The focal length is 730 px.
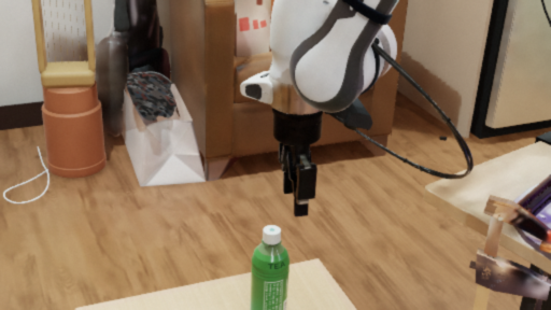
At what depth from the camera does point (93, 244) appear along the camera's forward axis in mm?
2300

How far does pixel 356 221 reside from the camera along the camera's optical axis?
248.7cm

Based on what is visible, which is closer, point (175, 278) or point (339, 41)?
point (339, 41)

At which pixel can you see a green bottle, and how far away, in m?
(267,261), 1.221 m

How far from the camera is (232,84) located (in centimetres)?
253.2

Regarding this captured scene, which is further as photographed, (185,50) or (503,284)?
(185,50)

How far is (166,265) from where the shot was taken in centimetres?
222.1

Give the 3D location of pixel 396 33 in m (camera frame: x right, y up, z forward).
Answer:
(0.441, 0.441, 2.675)

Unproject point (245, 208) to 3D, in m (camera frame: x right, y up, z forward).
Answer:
(-0.102, -0.184, 2.531)

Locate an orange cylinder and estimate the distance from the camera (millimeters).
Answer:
(75, 127), 2580 millimeters

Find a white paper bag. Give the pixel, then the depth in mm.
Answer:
(157, 156), 2608 mm

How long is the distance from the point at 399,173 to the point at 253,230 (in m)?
0.695

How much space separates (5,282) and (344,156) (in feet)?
4.479

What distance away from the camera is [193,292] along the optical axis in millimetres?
1400

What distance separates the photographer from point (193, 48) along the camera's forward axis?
8.492 ft

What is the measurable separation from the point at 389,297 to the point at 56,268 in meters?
0.985

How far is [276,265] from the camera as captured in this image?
1222 millimetres

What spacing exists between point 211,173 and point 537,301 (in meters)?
1.703

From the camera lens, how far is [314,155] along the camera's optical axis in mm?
2906

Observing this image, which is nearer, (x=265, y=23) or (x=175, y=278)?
(x=175, y=278)
